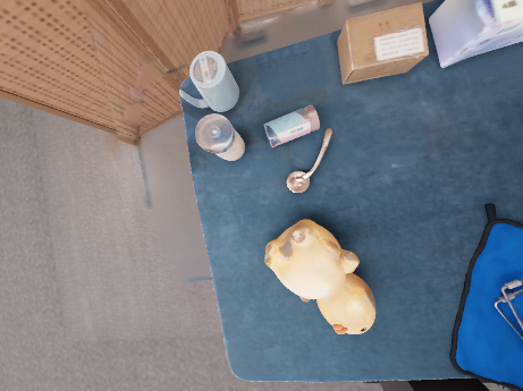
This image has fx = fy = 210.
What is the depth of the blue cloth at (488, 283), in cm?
37.4
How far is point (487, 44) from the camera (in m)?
0.337
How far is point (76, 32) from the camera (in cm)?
58.4
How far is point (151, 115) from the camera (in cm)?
113.4
